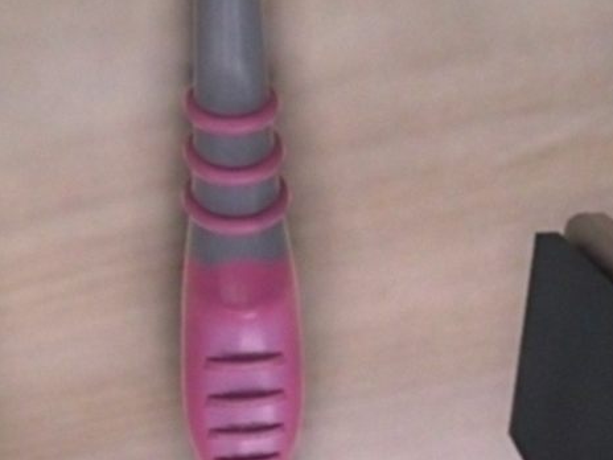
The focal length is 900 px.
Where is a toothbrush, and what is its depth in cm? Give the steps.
Pixel: (255, 329)
Edges: (182, 302), (298, 302)
Size in pixels = 298 − 182 = 116 px
True size ≈ 1.2 cm
Distance = focal length × true size / size in pixels = 900 × 1.2 / 116 = 9.3 cm
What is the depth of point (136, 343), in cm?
10.5
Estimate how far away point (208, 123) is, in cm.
7.9
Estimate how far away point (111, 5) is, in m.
0.079
